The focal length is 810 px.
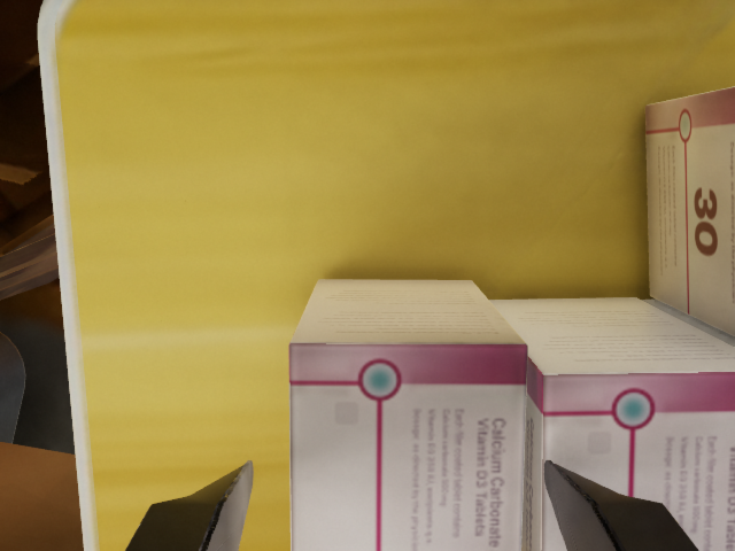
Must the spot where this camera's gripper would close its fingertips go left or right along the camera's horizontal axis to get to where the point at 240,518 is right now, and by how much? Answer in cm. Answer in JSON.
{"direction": "left", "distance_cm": 3.0}

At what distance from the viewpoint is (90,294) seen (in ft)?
0.865

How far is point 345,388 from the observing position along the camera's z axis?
0.561 feet

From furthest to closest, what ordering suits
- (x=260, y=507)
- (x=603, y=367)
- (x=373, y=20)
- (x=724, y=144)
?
(x=260, y=507)
(x=373, y=20)
(x=724, y=144)
(x=603, y=367)

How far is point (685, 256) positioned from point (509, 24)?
0.089 metres

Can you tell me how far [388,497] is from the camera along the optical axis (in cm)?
17.4

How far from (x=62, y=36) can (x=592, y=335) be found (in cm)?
18.3

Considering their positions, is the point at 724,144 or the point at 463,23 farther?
the point at 463,23

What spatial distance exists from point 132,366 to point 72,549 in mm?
217

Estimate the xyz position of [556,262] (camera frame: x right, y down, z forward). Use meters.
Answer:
(0.061, -0.004, 0.262)

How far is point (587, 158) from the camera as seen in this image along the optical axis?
25.7cm

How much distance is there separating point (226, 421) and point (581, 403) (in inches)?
5.38

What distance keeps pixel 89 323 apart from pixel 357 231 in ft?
0.306

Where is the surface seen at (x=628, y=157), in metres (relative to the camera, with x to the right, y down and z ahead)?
(0.083, -0.038, 0.257)

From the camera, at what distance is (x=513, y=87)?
10.00 inches

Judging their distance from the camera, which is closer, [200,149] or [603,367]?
[603,367]

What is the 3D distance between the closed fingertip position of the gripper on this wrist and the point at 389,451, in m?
0.006

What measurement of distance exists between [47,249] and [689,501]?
22.96 inches

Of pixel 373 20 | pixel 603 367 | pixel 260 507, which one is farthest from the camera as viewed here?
pixel 260 507

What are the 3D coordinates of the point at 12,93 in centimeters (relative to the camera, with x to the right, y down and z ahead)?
(-38.7, -19.8, 87.8)

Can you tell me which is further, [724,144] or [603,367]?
[724,144]

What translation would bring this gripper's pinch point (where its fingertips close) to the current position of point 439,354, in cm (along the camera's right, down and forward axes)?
(0.9, -2.4, 0.2)

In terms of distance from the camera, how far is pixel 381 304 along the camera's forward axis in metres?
0.215

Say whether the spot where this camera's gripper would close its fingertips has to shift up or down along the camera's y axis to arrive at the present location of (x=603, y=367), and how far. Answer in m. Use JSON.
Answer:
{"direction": "up", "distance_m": 0.020}

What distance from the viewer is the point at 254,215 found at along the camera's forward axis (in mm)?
260

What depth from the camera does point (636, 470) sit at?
0.568 feet

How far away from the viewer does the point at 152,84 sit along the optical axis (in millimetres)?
254
